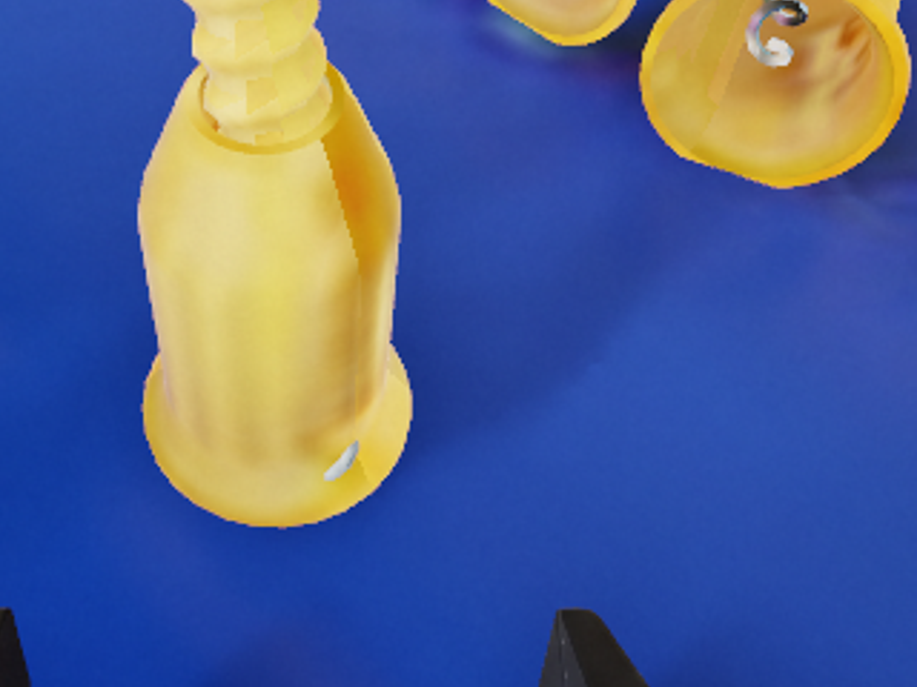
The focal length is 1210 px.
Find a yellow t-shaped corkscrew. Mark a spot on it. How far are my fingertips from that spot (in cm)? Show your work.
Where the fingertips would meet: at (284, 644), depth: about 10.9 cm
Yellow t-shaped corkscrew: at (276, 93), depth: about 10.3 cm
Ahead = object depth - fingertip depth = 10.3 - 10.9 = -0.6 cm
Right of the fingertips: about -0.1 cm
Down from the fingertips: about -4.9 cm
Distance = sqrt(ahead^2 + right^2 + down^2) = sqrt((-0.6)^2 + (-0.1)^2 + (-4.9)^2) = 4.9 cm
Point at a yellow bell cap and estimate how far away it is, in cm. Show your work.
Pixel: (285, 296)
Opposite edges: (149, 297), (395, 290)
Apparent size = sqrt((395 - 149)^2 + (297 - 290)^2) = 246 px
Physical size: about 2.5 cm
Distance = focal length * physical size / apparent size = 1210 * 2.5 / 246 = 12.3 cm
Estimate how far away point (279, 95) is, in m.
0.103
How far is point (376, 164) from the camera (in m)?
0.114
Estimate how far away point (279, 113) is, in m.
0.104
